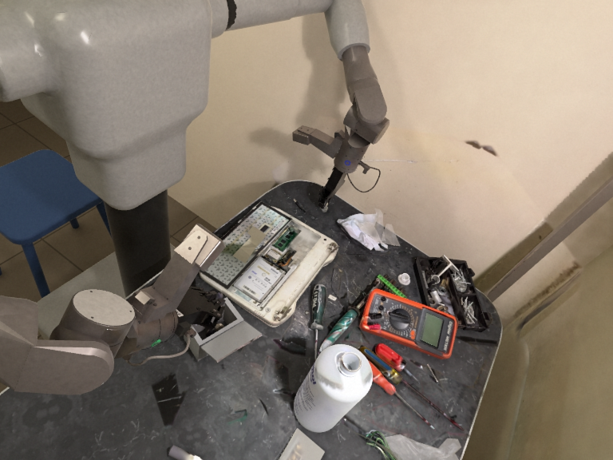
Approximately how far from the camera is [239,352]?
75.4 cm

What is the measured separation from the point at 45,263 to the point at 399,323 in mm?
1448

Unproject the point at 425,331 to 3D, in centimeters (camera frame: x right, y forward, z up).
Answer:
(25.1, 82.5, -21.2)

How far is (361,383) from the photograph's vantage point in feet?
1.860

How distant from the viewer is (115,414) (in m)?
0.641

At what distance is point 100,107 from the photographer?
533 millimetres

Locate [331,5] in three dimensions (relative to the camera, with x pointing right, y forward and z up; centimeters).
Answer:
(5.5, 85.3, 48.7)

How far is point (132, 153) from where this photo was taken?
0.649 m

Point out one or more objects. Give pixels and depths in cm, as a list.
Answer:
- clear plastic bag (405, 447): 69.1 cm
- white alcohol bottle (326, 396): 57.0 cm
- orange multimeter (407, 324): 82.4 cm
- crumpled white paper (357, 228): 99.5 cm
- flat patterned panel (254, 228): 90.8 cm
- green soldering iron (351, 314): 83.5 cm

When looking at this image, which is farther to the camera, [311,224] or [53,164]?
[53,164]

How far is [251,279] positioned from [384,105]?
1.491 feet

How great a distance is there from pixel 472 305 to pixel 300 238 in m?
0.450

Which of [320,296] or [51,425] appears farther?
[320,296]

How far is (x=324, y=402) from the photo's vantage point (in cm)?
58.5

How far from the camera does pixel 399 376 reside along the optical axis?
2.542 ft

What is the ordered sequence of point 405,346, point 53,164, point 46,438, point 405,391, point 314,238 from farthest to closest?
point 53,164, point 314,238, point 405,346, point 405,391, point 46,438

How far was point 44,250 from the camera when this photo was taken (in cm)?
160.4

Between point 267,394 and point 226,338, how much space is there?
0.443 feet
